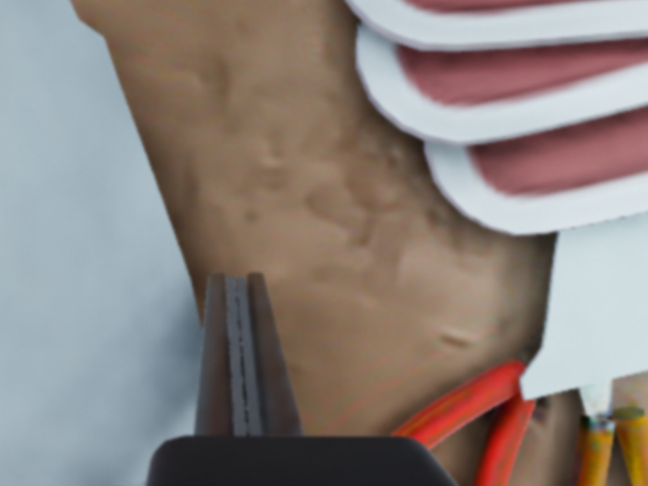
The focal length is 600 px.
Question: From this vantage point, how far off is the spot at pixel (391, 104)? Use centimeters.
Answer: 17.0cm

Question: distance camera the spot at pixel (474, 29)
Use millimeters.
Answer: 166mm

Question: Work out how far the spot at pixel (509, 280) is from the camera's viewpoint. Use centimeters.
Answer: 19.7cm

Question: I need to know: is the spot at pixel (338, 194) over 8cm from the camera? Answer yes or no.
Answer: Yes

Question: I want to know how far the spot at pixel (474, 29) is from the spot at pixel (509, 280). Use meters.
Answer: 0.076m

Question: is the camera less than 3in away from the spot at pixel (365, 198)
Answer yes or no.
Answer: No

